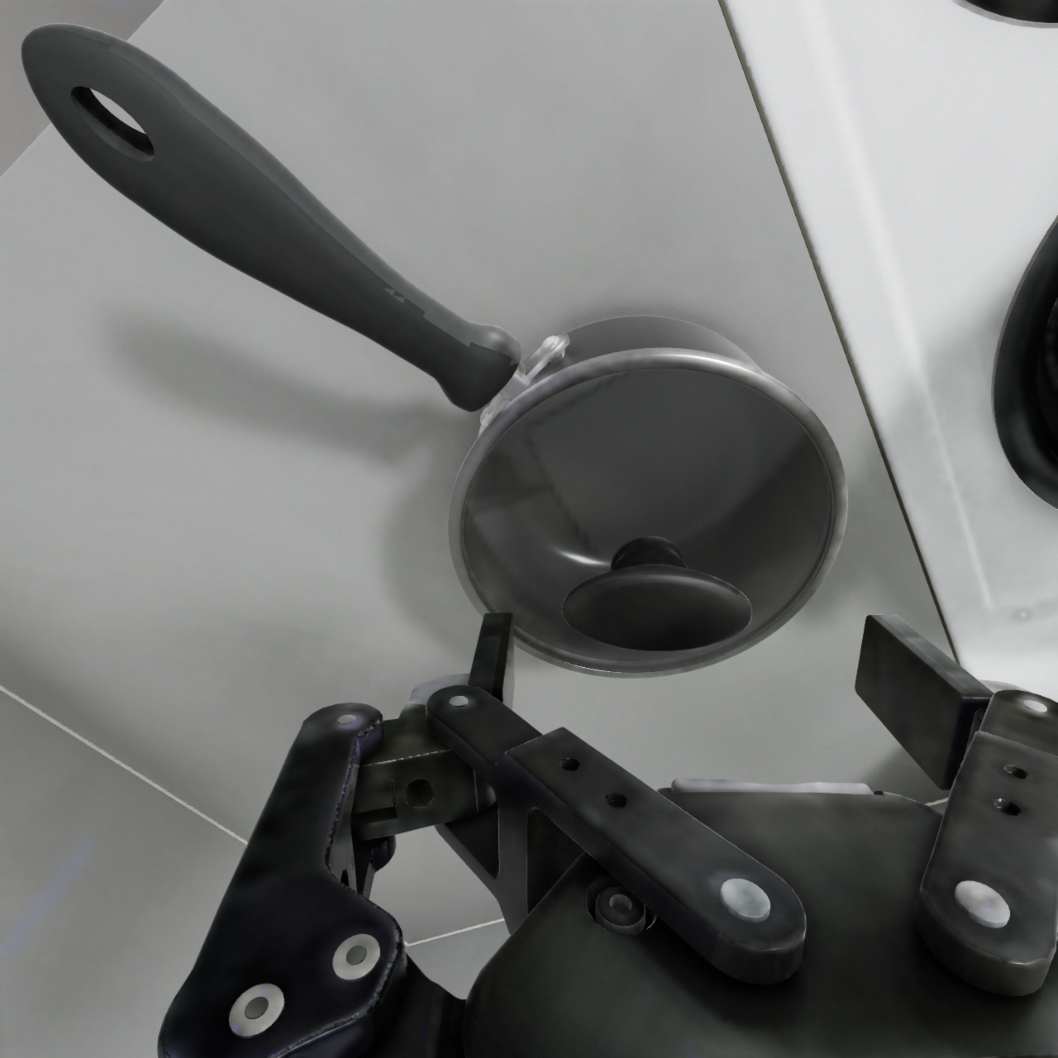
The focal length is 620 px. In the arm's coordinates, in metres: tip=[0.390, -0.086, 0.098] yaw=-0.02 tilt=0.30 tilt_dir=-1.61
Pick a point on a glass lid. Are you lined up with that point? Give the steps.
Glass lid: at (686, 490)
Spot straight below the gripper: (644, 501)
Gap right in the picture ≈ 0.015 m
Gap up in the picture ≈ 0.003 m
Picture right, in the arm's axes = (cos(yaw), sin(yaw)) = (cos(-0.02), sin(-0.02)) = (1.000, -0.020)
Picture up, in the arm's axes = (-sin(yaw), cos(yaw)) = (0.020, 1.000)
Move = gap right * picture right + gap up * picture up = 0.015 * (1.000, -0.020) + 0.003 * (0.020, 1.000) = (0.015, 0.003) m
New position = tip + move = (0.390, -0.086) + (0.015, 0.003) = (0.405, -0.083) m
Distance to move = sqrt(0.015^2 + 0.003^2) = 0.015 m
Lined up (within 0.02 m)? 0.015 < 0.02, so yes
